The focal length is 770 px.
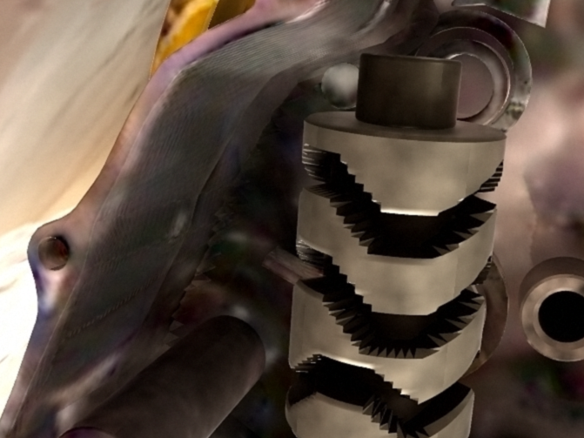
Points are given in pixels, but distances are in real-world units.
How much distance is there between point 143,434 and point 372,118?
0.225 ft

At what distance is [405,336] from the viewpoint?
0.439ft

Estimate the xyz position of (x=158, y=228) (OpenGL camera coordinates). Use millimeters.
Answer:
(-25, -2, -148)

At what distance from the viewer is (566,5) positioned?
15.2 centimetres

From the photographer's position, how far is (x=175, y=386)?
0.154m

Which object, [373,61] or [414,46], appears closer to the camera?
[373,61]

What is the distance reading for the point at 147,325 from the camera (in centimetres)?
17.2

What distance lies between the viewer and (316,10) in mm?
110

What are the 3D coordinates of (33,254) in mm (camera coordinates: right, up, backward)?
(-43, -6, -131)

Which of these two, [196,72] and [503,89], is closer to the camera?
[196,72]

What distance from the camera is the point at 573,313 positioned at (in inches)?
6.47

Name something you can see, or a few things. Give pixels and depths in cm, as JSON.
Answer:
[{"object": "grooved shift drum", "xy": [417, 313], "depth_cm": 12.7}]

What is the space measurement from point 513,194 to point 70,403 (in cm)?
10.2

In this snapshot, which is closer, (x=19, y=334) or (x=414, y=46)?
(x=414, y=46)

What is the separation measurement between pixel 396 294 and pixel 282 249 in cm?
6.0

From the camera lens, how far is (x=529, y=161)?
0.161 m

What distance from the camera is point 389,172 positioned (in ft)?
0.399

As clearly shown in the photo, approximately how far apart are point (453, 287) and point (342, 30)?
0.047m
